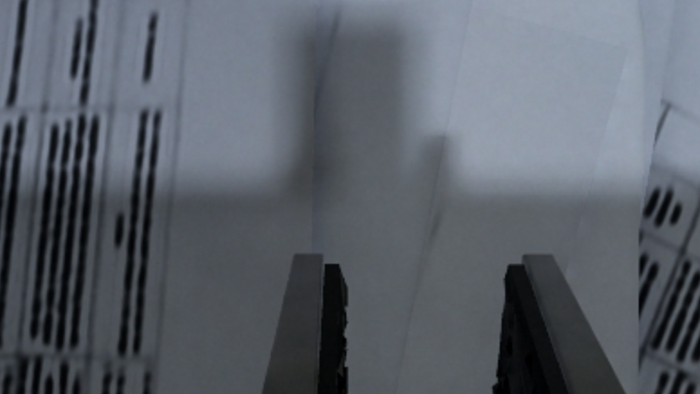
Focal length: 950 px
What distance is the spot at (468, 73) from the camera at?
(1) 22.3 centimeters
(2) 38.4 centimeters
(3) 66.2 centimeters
1
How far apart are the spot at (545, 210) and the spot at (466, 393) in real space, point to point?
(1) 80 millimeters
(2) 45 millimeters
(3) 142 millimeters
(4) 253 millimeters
2
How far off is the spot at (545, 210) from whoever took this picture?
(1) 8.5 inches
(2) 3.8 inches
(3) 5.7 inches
1
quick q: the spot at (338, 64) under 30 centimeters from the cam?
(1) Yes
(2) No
1
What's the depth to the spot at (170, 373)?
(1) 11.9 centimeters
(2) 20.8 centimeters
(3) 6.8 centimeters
2
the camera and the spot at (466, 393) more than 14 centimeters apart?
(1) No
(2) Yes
2
